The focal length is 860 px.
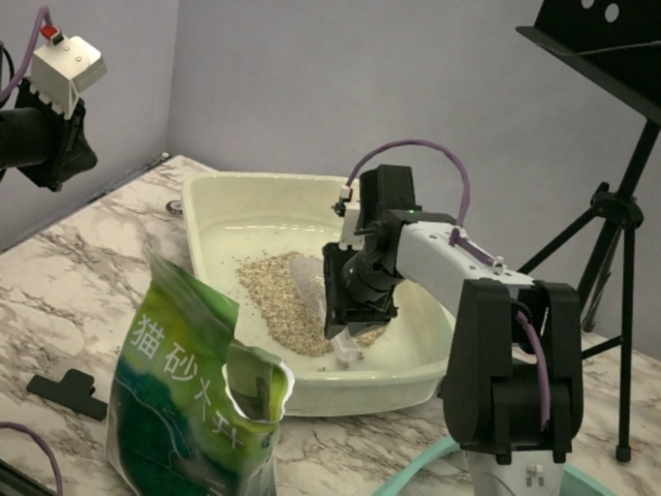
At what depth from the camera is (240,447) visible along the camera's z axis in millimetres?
775

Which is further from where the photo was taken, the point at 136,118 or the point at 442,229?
the point at 136,118

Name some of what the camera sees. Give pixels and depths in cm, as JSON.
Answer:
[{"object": "black tripod stand", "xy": [628, 50], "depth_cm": 97.1}, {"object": "black bag clip", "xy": [77, 384], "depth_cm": 101.1}]

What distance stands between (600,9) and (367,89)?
0.433m

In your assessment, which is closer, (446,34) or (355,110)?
(446,34)

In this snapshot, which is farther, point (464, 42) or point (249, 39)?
point (249, 39)

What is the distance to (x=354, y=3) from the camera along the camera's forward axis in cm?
130.3

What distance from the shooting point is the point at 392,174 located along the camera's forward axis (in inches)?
36.96

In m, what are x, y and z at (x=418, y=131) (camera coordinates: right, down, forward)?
(0.138, -0.181, 1.342)

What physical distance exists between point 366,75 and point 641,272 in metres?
0.512

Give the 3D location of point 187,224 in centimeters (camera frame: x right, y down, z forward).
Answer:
(-19.9, -3.2, 119.4)

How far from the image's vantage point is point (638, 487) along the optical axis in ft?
3.504

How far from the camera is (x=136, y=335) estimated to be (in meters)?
0.848

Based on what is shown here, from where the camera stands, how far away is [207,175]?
4.317ft

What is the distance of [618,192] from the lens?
1.049 meters

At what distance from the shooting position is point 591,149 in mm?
1233

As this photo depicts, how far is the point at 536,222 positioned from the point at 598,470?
1.306ft

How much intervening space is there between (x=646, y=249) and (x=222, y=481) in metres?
0.748
